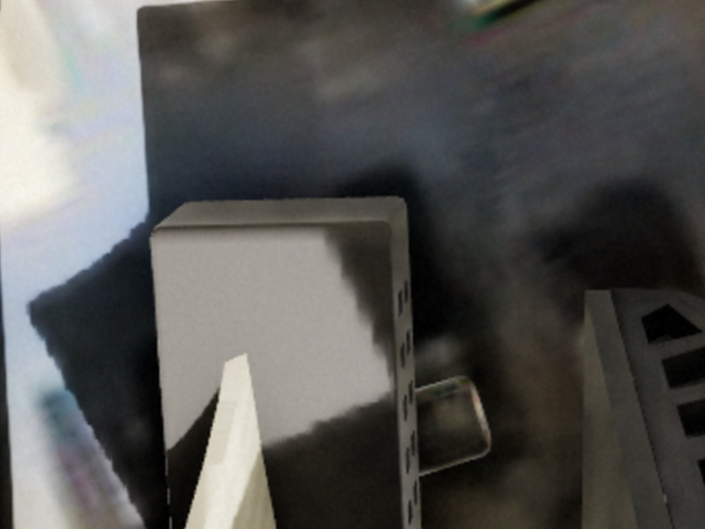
pixel column 648, row 348 depth: 3in
pixel column 142, row 172 depth from viewpoint: 4in
pixel column 403, row 244 depth (from camera): 3in
farther from camera (pixel column 663, row 372 vs pixel column 305, row 123): Pixel column 305, row 123
estimated depth of pixel column 97, row 436: 4in
estimated depth of pixel column 407, row 293: 3in
